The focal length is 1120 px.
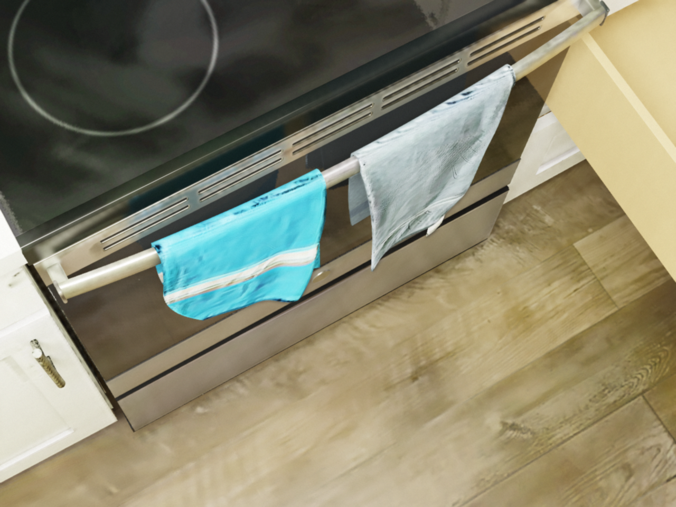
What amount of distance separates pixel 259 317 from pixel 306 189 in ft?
1.89

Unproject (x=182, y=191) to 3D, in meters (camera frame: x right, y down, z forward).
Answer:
(-0.171, -0.068, 1.231)

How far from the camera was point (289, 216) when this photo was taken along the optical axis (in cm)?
127.5

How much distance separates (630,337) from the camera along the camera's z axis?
2.09 meters

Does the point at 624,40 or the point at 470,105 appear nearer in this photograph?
the point at 470,105

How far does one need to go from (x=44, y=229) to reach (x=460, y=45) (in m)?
0.51

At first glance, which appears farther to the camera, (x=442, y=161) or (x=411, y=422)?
(x=411, y=422)

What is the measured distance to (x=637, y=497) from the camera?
1.99 m

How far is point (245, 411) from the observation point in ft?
6.61

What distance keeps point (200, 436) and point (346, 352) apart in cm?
30.4

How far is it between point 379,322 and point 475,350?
0.18 meters

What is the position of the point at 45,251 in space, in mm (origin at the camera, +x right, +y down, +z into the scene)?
(-306, -2, 1173)

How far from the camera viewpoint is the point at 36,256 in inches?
46.14

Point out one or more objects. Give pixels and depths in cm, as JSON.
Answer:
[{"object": "grey blue towel", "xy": [452, 133], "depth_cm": 132.8}, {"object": "bright blue towel", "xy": [255, 231], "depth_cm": 126.5}]

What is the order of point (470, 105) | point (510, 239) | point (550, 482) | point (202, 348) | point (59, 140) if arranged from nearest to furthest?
point (59, 140), point (470, 105), point (202, 348), point (550, 482), point (510, 239)

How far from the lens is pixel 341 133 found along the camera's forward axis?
52.29 inches

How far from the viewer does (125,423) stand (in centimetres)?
199.8

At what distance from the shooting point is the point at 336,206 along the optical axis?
1.54 metres
